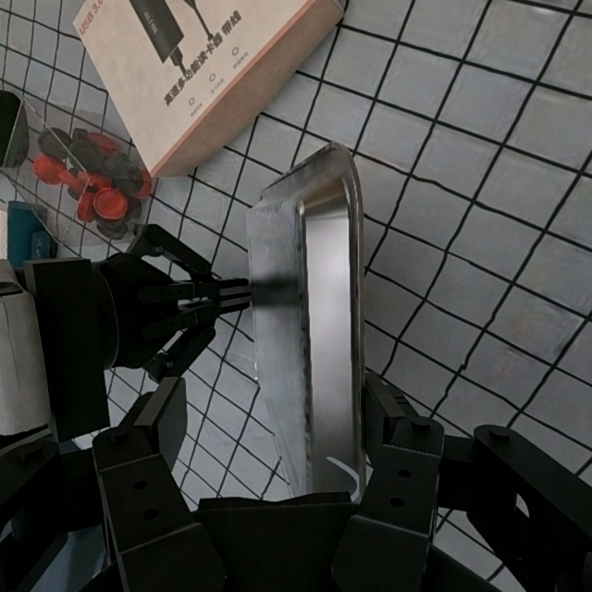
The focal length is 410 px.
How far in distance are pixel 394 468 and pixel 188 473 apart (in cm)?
44.8

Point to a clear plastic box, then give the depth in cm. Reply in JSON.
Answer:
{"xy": [59, 166], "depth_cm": 36.2}

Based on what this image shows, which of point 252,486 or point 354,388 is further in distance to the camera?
point 252,486

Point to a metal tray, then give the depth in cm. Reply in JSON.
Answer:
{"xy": [306, 307], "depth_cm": 14.3}

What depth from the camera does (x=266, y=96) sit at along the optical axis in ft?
1.087

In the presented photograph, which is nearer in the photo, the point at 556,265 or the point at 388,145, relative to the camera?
the point at 556,265

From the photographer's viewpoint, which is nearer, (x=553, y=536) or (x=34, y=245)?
(x=553, y=536)

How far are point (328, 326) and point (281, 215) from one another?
0.053m

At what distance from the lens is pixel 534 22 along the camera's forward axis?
247 millimetres

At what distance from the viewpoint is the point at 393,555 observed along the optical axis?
5.9 centimetres

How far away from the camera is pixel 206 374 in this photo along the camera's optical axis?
429 mm

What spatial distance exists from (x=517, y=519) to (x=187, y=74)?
1.120 ft

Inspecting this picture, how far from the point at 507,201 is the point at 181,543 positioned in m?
0.278

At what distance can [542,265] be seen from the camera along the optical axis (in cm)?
26.7

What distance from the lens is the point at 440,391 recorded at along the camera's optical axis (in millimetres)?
313

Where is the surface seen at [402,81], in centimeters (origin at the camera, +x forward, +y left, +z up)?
(28.8, -7.4, 14.9)

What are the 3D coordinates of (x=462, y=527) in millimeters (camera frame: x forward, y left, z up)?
(323, -130, -181)

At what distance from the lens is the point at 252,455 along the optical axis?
1.373 ft

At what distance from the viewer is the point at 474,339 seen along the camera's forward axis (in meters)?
0.295
